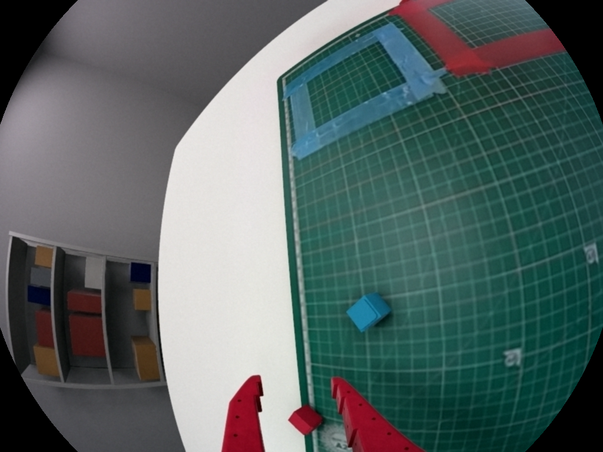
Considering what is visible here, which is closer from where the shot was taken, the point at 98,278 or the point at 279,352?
the point at 279,352

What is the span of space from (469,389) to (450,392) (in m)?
0.012

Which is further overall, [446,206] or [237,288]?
[237,288]

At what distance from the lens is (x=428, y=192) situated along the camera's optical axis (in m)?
0.118

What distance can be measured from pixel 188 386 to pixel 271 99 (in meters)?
0.518

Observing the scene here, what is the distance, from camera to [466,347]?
85 mm

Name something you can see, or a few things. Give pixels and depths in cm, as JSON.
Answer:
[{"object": "red block", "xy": [304, 414], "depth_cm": 12.8}, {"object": "blue block", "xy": [358, 313], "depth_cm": 11.2}]

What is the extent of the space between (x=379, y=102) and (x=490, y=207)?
11.5cm

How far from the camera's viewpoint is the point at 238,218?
252mm

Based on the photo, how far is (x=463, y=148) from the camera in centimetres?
10.4

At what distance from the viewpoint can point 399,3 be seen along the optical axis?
0.139 metres

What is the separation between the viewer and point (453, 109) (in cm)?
10.9

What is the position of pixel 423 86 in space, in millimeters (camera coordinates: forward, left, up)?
(124, -92, 106)

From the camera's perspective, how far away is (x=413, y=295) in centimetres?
11.4

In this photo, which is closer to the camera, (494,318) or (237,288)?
(494,318)

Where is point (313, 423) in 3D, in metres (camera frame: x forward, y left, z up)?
(0.120, -0.009, -0.152)

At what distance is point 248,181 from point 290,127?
8.2 centimetres

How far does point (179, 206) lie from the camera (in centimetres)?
43.1
